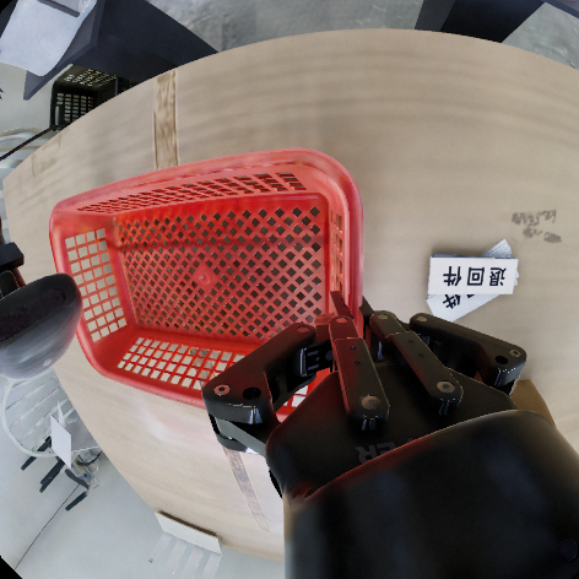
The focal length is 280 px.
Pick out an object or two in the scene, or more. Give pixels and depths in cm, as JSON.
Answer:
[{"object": "white return label", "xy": [471, 277], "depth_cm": 18.6}, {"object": "black barcode scanner", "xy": [28, 320], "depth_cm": 8.5}, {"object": "red plastic basket", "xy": [82, 212], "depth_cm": 20.8}, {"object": "white chair", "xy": [44, 437], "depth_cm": 64.3}]

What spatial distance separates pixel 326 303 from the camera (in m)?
0.226

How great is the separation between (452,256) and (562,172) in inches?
5.47

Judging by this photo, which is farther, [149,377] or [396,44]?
[149,377]

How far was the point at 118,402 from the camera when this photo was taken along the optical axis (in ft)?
1.289

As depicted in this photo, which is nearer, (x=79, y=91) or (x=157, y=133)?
(x=157, y=133)

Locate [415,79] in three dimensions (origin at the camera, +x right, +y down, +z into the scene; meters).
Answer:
(0.093, -0.157, 0.150)

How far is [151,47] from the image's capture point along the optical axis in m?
0.313

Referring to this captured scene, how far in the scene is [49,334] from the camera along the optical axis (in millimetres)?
98

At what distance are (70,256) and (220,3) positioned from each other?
1.183 m

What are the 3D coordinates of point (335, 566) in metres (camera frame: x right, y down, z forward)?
(0.006, 0.041, 0.026)

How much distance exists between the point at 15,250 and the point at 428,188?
0.301 m

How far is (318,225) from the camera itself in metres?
0.204

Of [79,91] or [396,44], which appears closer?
[396,44]

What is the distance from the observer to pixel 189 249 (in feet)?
0.788

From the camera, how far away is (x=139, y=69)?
1.205ft

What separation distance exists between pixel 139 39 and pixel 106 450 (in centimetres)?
90.5

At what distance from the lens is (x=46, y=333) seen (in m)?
0.094
